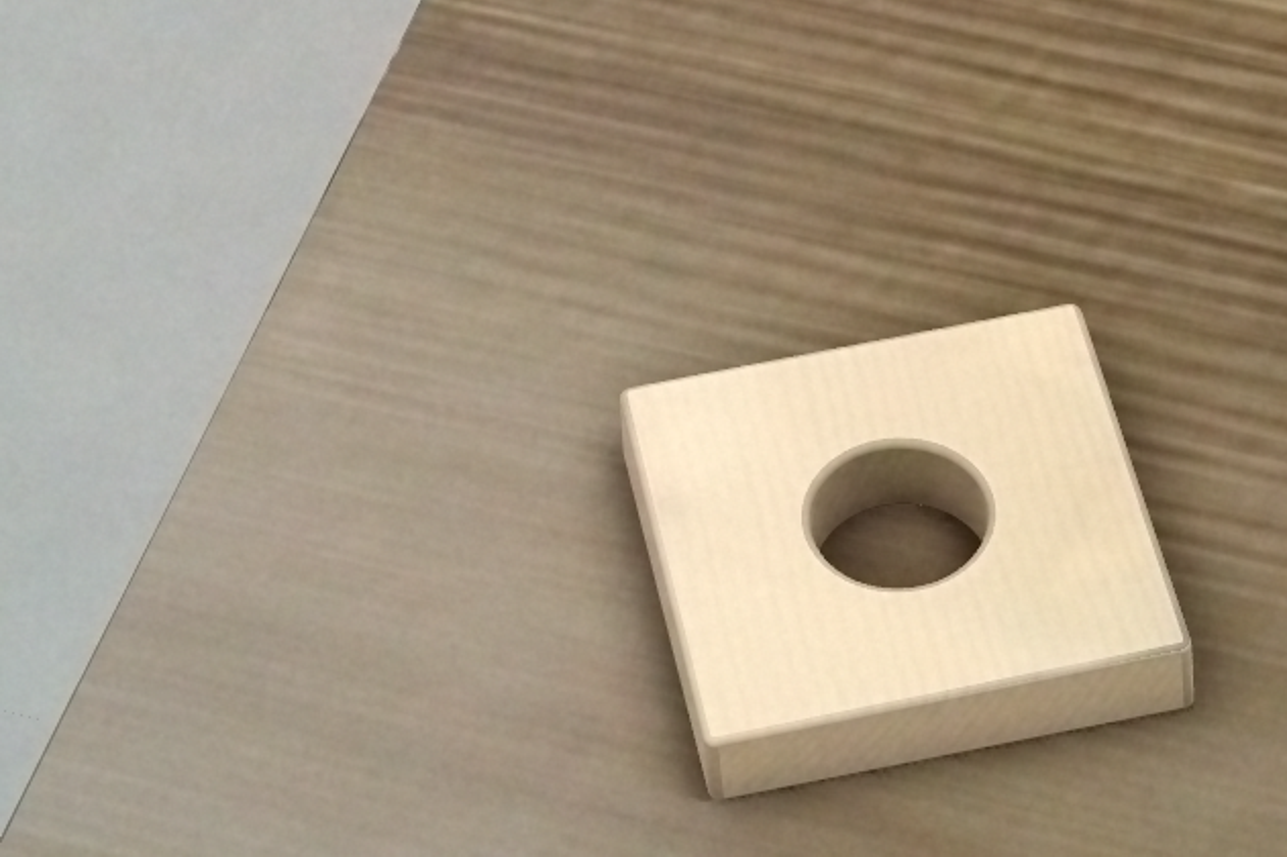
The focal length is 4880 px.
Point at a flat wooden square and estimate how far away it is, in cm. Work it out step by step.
Pixel: (992, 411)
Endpoints: (659, 597), (1143, 501)
Apparent size = √((1143 - 659)² + (597 - 501)²) = 493 px
Actual size ≈ 4.7 cm
Depth = focal length × actual size / apparent size = 4880 × 4.7 / 493 = 46.5 cm
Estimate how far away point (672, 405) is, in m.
0.469
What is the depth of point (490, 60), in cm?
51.3
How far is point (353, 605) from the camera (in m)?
0.467
